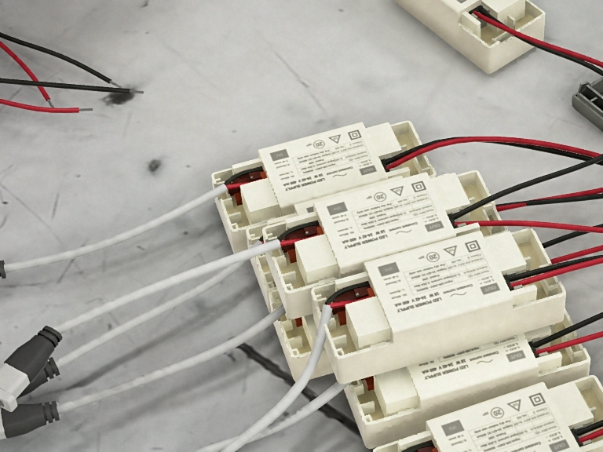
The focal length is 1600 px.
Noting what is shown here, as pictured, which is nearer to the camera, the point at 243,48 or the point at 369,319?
the point at 369,319

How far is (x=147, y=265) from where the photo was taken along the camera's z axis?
76.7cm

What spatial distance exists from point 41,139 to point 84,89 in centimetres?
5.1

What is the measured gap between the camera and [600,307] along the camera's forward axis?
0.732m

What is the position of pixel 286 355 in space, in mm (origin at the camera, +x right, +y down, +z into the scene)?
(-7, 58, 717)

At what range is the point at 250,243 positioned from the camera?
0.748 m

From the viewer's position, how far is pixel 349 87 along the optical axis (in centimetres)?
83.5

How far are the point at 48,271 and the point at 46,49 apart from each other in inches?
5.33

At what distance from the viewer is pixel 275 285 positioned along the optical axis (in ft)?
2.422

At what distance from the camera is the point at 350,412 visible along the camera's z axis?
70.5 centimetres

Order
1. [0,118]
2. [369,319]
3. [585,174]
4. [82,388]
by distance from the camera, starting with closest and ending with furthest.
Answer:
[369,319]
[82,388]
[585,174]
[0,118]

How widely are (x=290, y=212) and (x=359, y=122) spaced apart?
0.061 meters

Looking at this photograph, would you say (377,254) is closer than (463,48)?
Yes

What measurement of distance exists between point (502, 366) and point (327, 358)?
3.13 inches

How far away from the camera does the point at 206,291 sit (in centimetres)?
75.4

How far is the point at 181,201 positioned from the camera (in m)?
0.792

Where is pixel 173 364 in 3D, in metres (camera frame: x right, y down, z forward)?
(-0.057, 0.061, 0.703)

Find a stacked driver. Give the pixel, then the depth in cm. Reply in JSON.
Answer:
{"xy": [260, 262], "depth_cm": 74.3}
